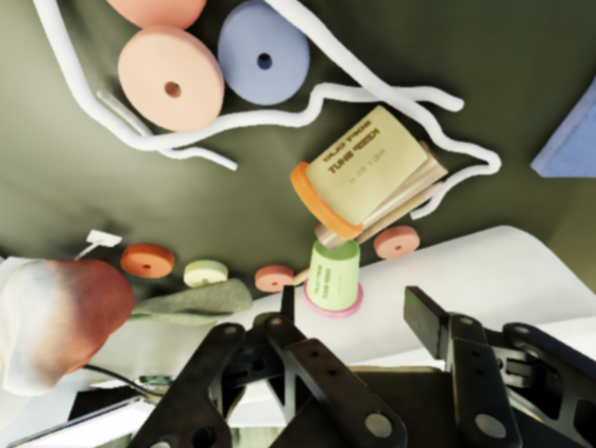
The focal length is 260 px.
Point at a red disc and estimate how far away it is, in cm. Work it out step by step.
Position in the image: (274, 272)
Opposite edges: (255, 278), (294, 278)
Span in the image = 294 - 255 = 39 px
Physical span ~ 3.6 cm
Depth = focal length * physical span / span in the image = 260 * 3.6 / 39 = 24.0 cm
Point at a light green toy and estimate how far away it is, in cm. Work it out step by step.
Position in the image: (333, 294)
Opposite edges: (309, 272), (357, 276)
Span in the image = sqrt((357 - 309)**2 + (276 - 272)**2) = 48 px
Physical span ~ 3.7 cm
Depth = focal length * physical span / span in the image = 260 * 3.7 / 48 = 20.0 cm
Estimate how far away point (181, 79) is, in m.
0.099
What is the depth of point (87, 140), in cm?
13.6
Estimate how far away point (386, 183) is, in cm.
12.5
